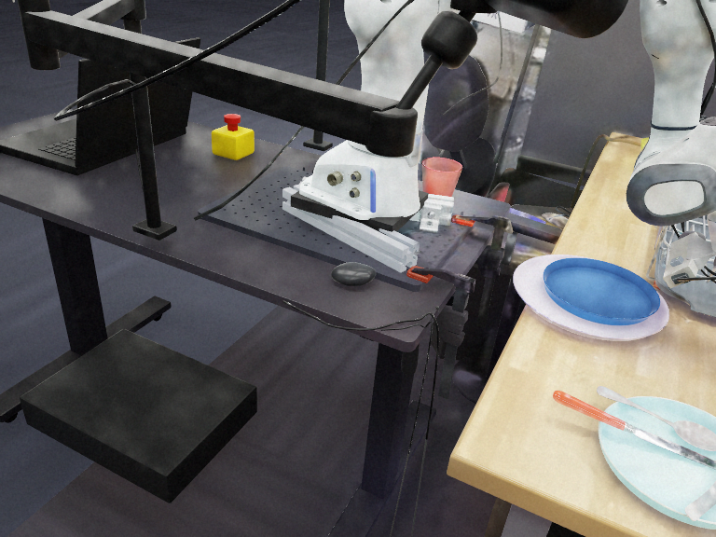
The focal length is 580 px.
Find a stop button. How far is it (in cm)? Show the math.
Position in the image: (240, 144)
Edges: (233, 113), (233, 159)
Size in the image = 159 - 113 = 46 px
Physical size ≈ 10.4 cm
Distance = focal length × physical size / size in the image = 580 × 10.4 / 46 = 131.1 cm
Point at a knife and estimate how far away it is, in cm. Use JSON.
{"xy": [701, 459], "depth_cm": 67.8}
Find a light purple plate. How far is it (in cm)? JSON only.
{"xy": [535, 296], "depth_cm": 96.9}
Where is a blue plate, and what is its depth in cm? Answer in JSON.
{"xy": [628, 296], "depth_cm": 98.3}
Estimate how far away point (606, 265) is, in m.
1.039
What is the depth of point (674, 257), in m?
0.837
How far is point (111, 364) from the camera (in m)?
1.654
